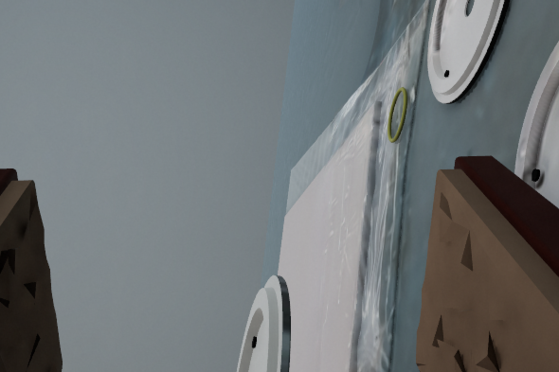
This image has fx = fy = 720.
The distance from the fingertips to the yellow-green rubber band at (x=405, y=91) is 38.4 cm.
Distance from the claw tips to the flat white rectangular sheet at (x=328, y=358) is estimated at 44.6 cm.
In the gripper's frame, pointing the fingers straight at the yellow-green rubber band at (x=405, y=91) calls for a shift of 10.7 cm right and 6.5 cm down.
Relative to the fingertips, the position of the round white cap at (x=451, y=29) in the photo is higher.
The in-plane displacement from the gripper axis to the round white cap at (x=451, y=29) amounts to 11.5 cm right and 2.3 cm down.
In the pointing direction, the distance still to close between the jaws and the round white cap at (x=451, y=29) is 31.6 cm.
